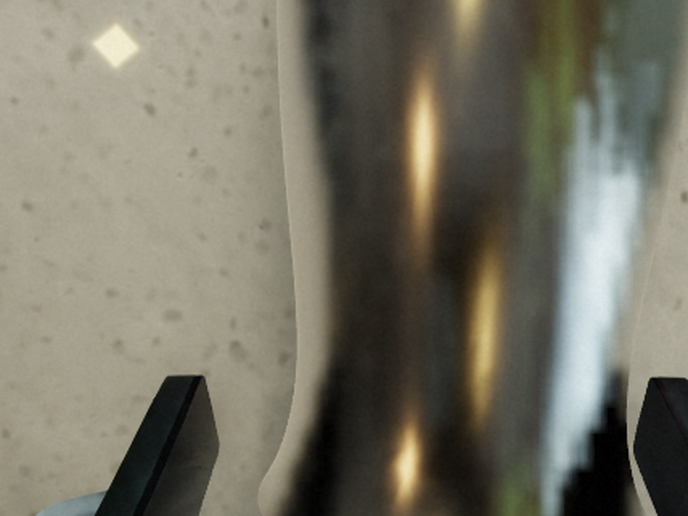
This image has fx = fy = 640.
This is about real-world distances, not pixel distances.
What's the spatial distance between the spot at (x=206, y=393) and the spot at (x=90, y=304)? ~5.8 cm.
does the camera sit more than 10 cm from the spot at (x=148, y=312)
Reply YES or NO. YES.
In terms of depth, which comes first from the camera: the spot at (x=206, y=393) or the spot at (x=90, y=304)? The spot at (x=206, y=393).
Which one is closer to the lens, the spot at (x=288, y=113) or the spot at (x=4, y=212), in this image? The spot at (x=288, y=113).
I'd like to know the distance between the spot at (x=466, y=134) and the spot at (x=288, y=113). ~3.8 cm.
